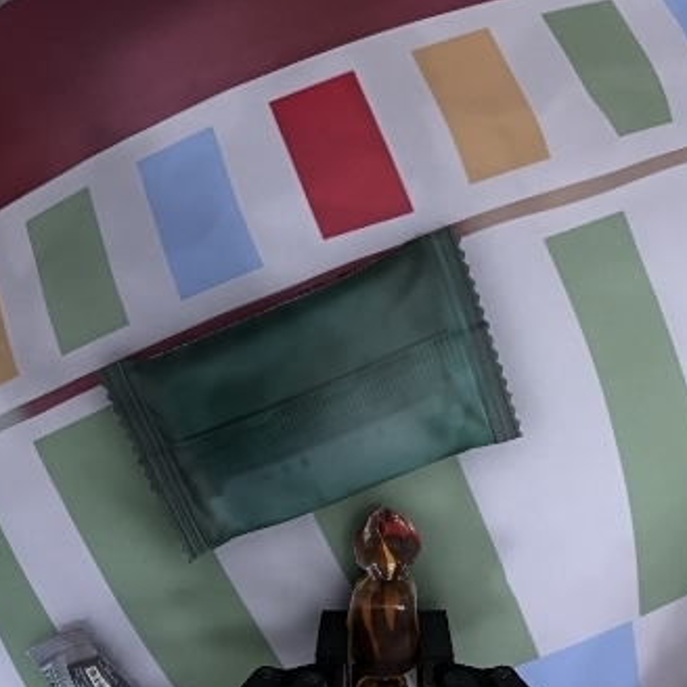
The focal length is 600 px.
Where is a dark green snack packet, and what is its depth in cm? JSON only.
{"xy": [315, 386], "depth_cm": 13.6}
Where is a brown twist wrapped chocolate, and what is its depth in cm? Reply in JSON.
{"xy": [388, 646], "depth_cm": 13.7}
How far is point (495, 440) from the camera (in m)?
0.140
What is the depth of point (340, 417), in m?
0.137
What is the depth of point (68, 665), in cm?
14.9
